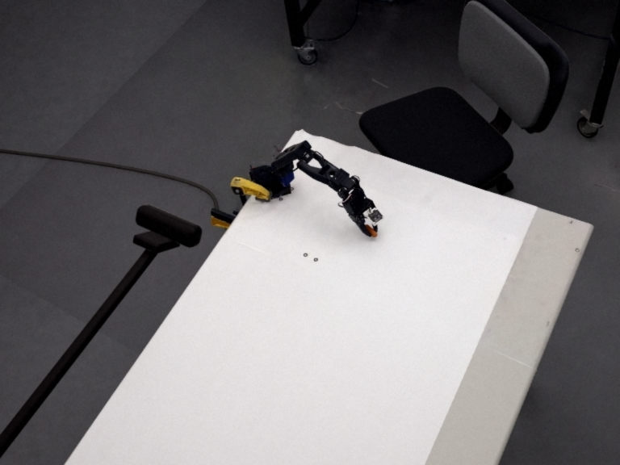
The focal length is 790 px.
Could you work out the distance between the point at (535, 233) and the chair @ (458, 147), in m?
Answer: 0.81 metres
If I'm looking through this camera, how far away is the point at (198, 433), in m?
Answer: 1.87 metres
which is nearer, the chair @ (458, 147) or the point at (530, 306)
Answer: the point at (530, 306)
What's the distance from my viewpoint to the point at (213, 416), in m?
Answer: 1.89 metres
